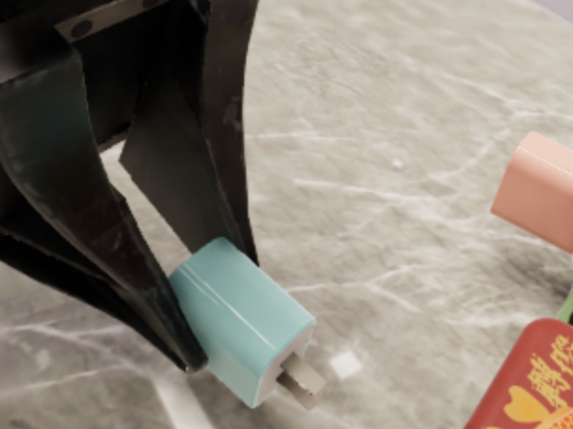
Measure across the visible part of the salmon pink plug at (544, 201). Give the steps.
Physical span ≈ 4.2 cm
Edges: (529, 233), (570, 150)
Apparent span = √((570 − 529)² + (233 − 150)²) = 93 px
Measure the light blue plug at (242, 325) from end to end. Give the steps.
Physical span ≈ 6.1 cm
Edges: (178, 266), (321, 398)
Apparent span = √((321 − 178)² + (398 − 266)²) = 195 px
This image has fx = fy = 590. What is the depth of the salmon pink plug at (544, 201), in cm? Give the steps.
Distance = focal length × physical span ÷ apparent span = 590 × 4.2 ÷ 93 = 26.6 cm
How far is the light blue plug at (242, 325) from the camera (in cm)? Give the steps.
Distance = focal length × physical span ÷ apparent span = 590 × 6.1 ÷ 195 = 18.5 cm
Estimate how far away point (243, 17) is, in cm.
15.8
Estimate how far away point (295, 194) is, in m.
0.332
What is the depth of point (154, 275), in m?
0.174
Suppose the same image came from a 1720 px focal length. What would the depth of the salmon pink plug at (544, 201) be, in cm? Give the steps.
Distance = focal length × physical span ÷ apparent span = 1720 × 4.2 ÷ 93 = 77.7 cm
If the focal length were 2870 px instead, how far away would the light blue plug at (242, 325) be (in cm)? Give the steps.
Distance = focal length × physical span ÷ apparent span = 2870 × 6.1 ÷ 195 = 89.8 cm
